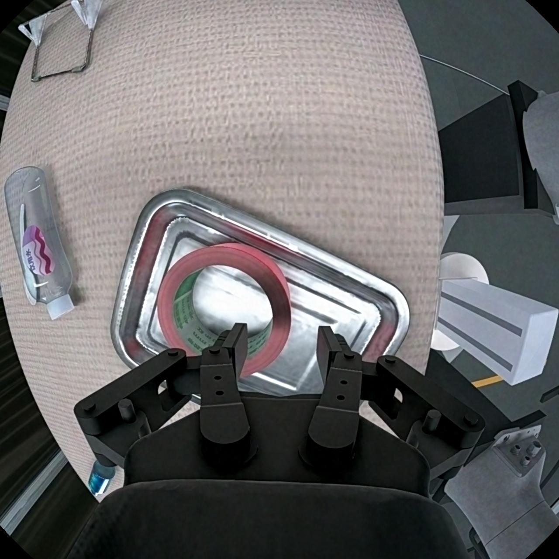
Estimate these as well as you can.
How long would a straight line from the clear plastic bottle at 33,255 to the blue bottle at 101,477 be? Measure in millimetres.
~350 mm.
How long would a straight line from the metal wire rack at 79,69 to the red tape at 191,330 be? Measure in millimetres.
~353 mm.
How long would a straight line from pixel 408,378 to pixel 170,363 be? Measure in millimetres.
~96 mm.
